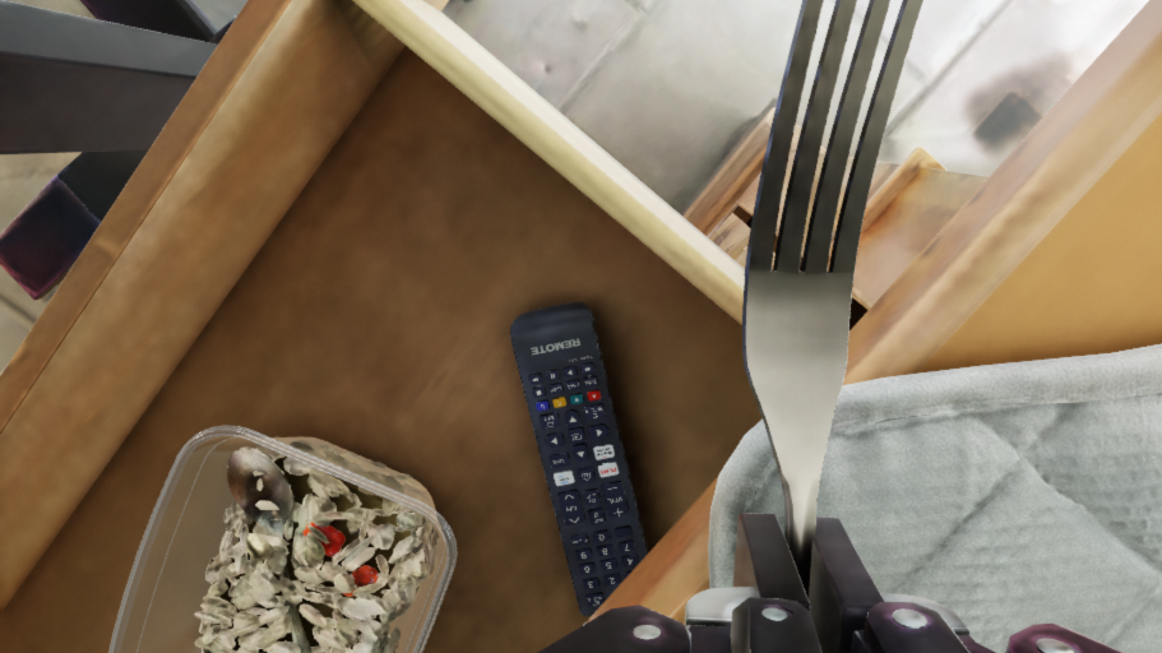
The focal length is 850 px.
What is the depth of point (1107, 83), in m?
0.194
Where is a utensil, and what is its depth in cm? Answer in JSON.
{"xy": [805, 388], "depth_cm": 15.5}
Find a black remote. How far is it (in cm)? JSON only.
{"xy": [569, 392], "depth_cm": 43.6}
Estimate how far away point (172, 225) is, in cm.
32.8
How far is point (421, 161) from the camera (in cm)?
42.9
